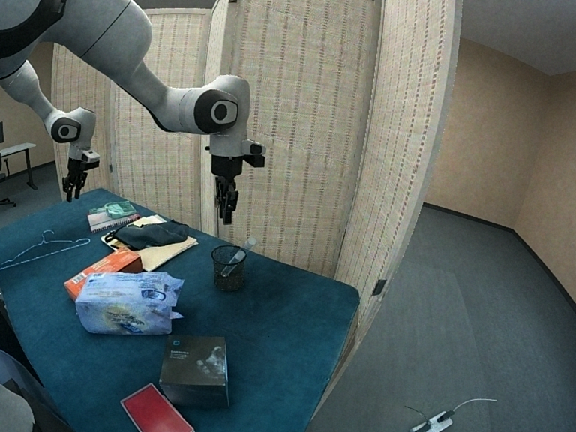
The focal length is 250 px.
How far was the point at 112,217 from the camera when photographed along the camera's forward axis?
0.841 m

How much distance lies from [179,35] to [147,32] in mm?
974

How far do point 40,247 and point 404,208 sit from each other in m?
1.146

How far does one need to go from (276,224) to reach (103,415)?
81.4 cm

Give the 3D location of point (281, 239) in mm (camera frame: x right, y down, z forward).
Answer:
(-25, 92, 992)

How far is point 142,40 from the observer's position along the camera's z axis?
251 mm

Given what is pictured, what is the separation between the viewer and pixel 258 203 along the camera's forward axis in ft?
2.984

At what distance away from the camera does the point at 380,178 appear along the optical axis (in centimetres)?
65.7

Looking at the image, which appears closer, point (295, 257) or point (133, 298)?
point (133, 298)

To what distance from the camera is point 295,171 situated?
0.876 metres

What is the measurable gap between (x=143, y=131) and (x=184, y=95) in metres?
0.880

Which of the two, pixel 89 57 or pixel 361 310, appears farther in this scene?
pixel 361 310

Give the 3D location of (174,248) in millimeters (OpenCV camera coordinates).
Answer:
(-364, 104, 757)

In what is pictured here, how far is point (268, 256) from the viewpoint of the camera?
1.015 metres

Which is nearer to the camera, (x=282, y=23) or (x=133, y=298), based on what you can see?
(x=133, y=298)

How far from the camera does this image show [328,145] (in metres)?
0.851

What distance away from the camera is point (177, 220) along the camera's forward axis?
4.463ft
